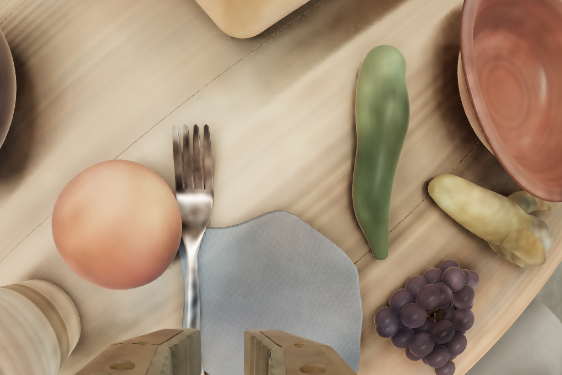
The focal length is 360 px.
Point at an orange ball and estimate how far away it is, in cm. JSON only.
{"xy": [103, 224], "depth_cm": 15.2}
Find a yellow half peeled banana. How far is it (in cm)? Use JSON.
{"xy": [479, 209], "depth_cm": 19.2}
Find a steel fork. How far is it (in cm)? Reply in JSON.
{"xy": [195, 221], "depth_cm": 21.4}
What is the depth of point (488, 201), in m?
0.19
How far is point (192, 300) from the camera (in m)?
0.21
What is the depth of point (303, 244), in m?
0.21
